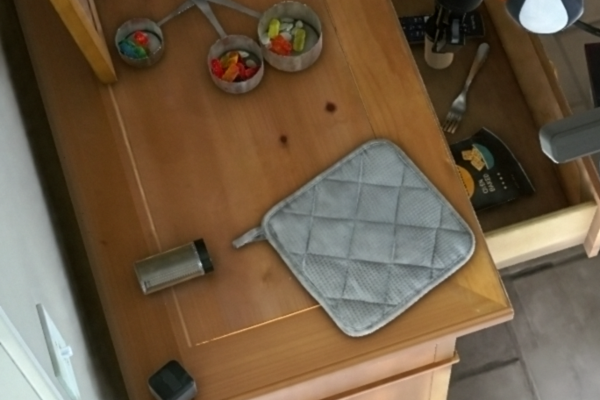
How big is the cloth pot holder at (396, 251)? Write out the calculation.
Real span ≈ 21.3 cm
Edge pixels: (304, 286), (432, 184)
Span in the image = sqrt((432 - 304)^2 + (286 - 184)^2) = 164 px
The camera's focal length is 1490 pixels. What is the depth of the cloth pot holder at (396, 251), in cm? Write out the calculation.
Depth = focal length * real span / span in the image = 1490 * 21.3 / 164 = 193.5 cm
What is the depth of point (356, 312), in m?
1.846
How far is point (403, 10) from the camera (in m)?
2.317
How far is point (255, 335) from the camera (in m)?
1.840
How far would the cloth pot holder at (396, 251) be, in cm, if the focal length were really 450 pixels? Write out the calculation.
Depth = focal length * real span / span in the image = 450 * 21.3 / 164 = 58.4 cm
